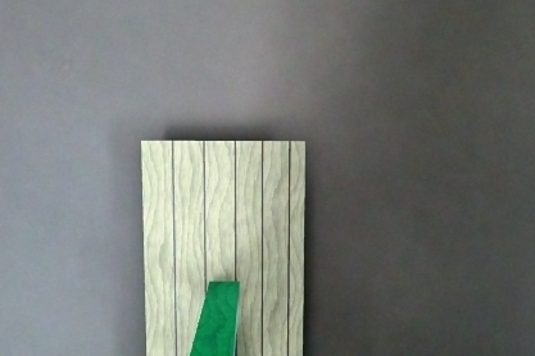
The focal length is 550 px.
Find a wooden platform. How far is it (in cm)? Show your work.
Position in the image: (208, 238)
Edge pixels: (146, 323), (302, 323)
Apparent span = 302 - 146 = 156 px
Real span ≈ 8.3 cm
Depth = focal length × real span / apparent span = 550 × 8.3 / 156 = 29.3 cm
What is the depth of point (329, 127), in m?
0.306
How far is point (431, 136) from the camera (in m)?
0.307
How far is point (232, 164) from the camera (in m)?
0.283
